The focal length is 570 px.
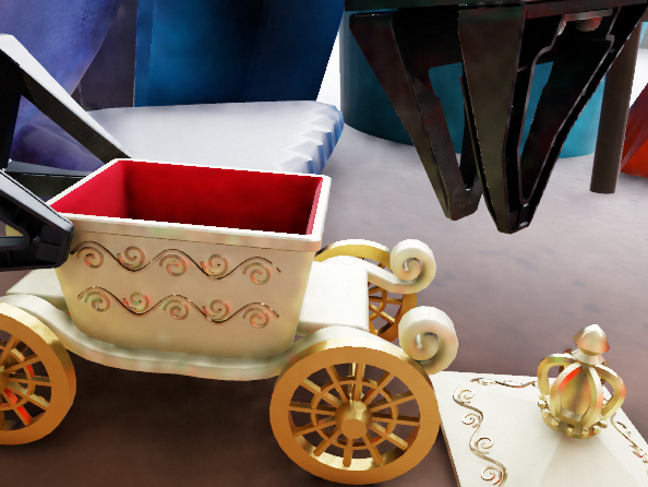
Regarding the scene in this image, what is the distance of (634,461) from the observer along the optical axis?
0.657ft

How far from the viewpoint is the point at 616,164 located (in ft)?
1.693

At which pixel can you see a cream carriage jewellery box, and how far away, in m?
(246, 248), 0.173 m

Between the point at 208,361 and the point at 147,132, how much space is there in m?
0.236

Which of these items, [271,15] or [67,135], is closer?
[67,135]

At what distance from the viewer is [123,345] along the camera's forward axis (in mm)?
196

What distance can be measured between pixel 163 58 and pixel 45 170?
259 millimetres

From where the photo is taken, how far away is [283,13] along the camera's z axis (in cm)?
50.0

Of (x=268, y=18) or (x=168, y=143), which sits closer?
(x=168, y=143)

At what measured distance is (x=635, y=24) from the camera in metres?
0.178

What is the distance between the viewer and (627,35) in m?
0.180

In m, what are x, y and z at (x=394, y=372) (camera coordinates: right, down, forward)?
(0.021, 0.039, 0.176)

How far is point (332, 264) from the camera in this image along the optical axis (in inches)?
9.17

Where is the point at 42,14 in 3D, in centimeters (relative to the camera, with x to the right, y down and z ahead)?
(-22.0, -17.9, 43.2)

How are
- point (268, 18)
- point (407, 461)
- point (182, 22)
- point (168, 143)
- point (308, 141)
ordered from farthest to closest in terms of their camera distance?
point (268, 18) → point (182, 22) → point (308, 141) → point (168, 143) → point (407, 461)

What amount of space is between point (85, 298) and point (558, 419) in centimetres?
16.0

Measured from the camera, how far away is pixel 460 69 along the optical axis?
59.4cm

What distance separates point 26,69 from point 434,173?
0.543 ft
